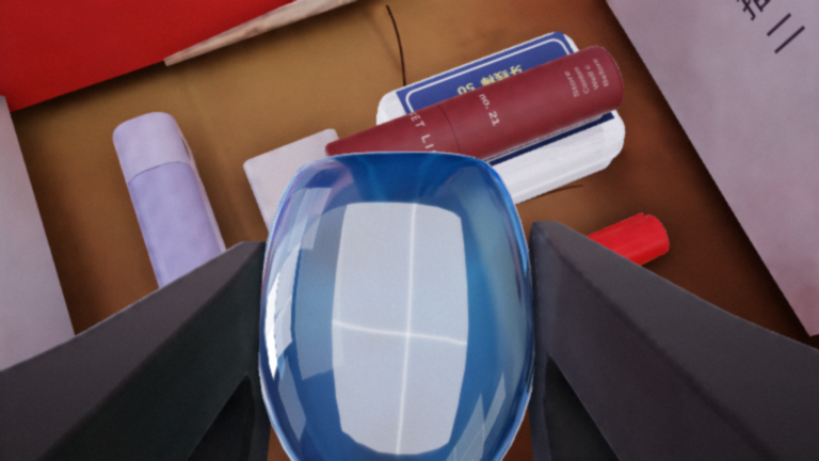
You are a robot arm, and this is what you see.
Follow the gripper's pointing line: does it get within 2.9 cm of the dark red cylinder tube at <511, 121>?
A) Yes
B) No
B
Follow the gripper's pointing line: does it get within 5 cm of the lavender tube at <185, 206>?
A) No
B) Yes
A
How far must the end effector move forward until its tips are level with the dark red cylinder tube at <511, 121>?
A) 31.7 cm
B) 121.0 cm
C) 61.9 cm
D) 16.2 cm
D
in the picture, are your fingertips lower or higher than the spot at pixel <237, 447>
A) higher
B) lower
A
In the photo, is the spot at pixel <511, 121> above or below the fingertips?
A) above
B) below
A
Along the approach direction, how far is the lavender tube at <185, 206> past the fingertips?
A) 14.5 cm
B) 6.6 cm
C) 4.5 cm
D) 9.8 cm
A
